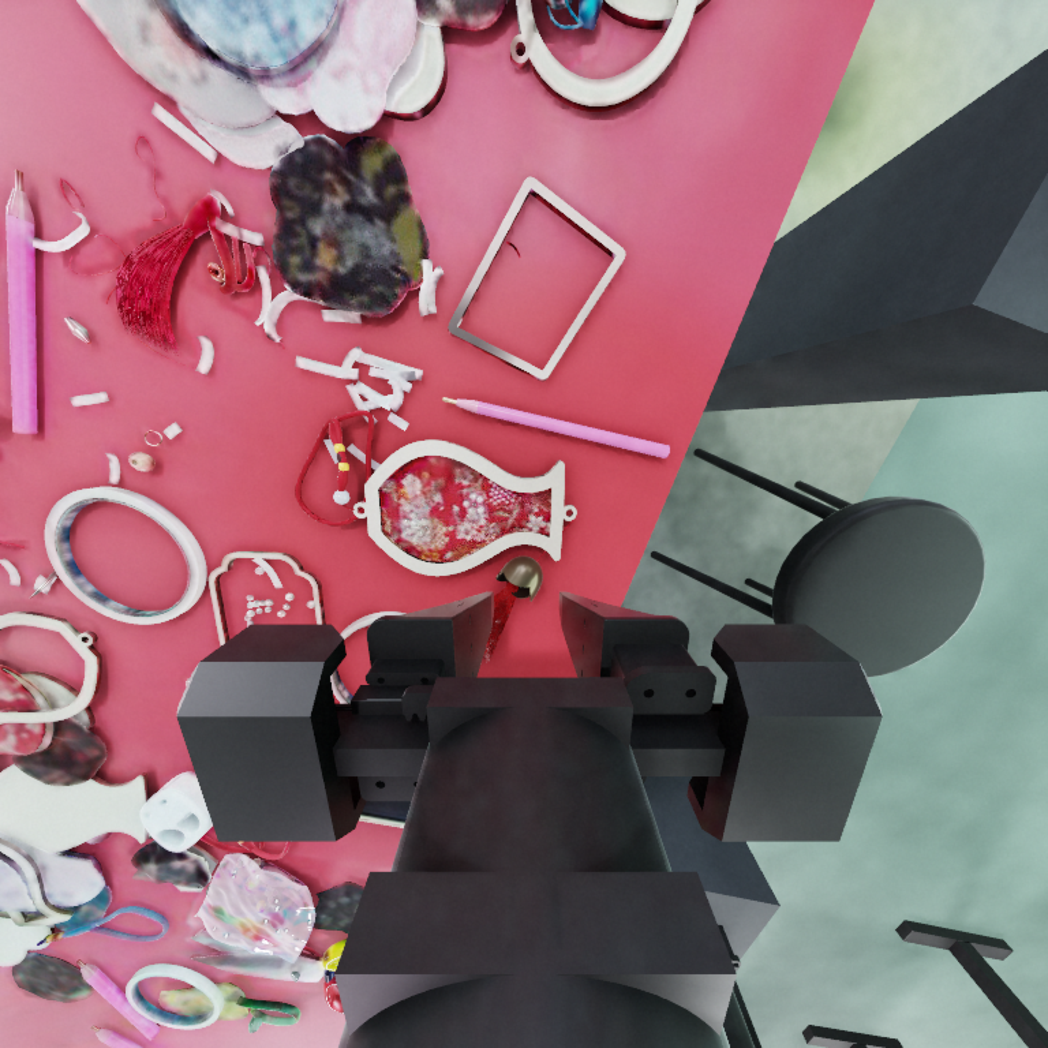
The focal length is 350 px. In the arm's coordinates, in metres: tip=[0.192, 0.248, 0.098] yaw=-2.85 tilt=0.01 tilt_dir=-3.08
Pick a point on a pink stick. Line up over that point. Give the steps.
Pink stick: pixel (17, 223)
Where the gripper would land: (526, 586)
Gap right in the image ≈ -0.247 m
Gap up in the image ≈ 0.184 m
Image right, in the arm's axes = (cos(yaw), sin(yaw)) = (cos(-2.85), sin(-2.85)) = (-0.958, -0.287)
Image up, in the arm's axes = (-sin(yaw), cos(yaw)) = (0.287, -0.958)
Move = gap right × image right + gap up × image up = -0.247 × (-0.958, -0.287) + 0.184 × (0.287, -0.958) = (0.289, -0.105) m
Target = tip + move = (0.192, 0.248) + (0.289, -0.105) = (0.481, 0.143) m
Length of the move = √(0.289² + (-0.105)²) = 0.307 m
Lined up already (within 0.02 m)? 0.307 ≥ 0.02, so no
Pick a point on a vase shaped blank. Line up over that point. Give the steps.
Vase shaped blank: pixel (81, 805)
Where the gripper would land: (526, 586)
Gap right in the image ≈ -0.346 m
Gap up in the image ≈ -0.196 m
Image right, in the arm's axes = (cos(yaw), sin(yaw)) = (cos(-2.85), sin(-2.85)) = (-0.958, -0.287)
Image up, in the arm's axes = (-sin(yaw), cos(yaw)) = (0.287, -0.958)
Move = gap right × image right + gap up × image up = -0.346 × (-0.958, -0.287) + (-0.196) × (0.287, -0.958) = (0.275, 0.287) m
Target = tip + move = (0.192, 0.248) + (0.275, 0.287) = (0.467, 0.535) m
Length of the move = √(0.275² + 0.287²) = 0.397 m
Lined up already (within 0.02 m)? 0.397 ≥ 0.02, so no
